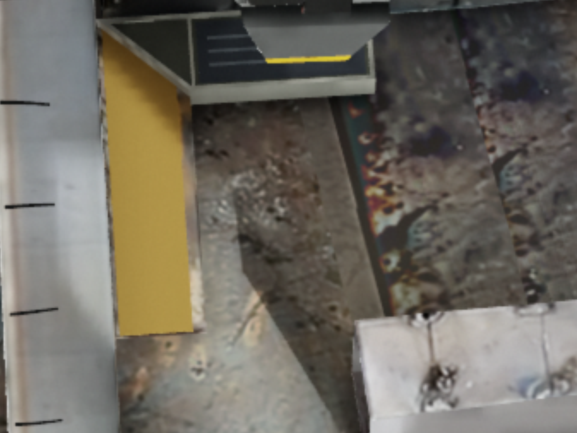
What's the camera's distance to point (89, 115)? Answer: Point (89, 115) sits about 5.9 feet away.
Judging from the image, how far is point (175, 137) from the grey rectangular beam @ (62, 281)? Answer: Just about 0.4 feet.
From the camera, how far is point (175, 137)? Answer: 6.0 feet.
How far into the scene is the grey rectangular beam @ (62, 281), counting from the camera? Answer: 5.8 feet, roughly.
How far back from the lens is point (2, 91)? Answer: 5.9 feet or so.
What is the distance between the camera and point (11, 52)? Answer: I'd say 5.9 feet.
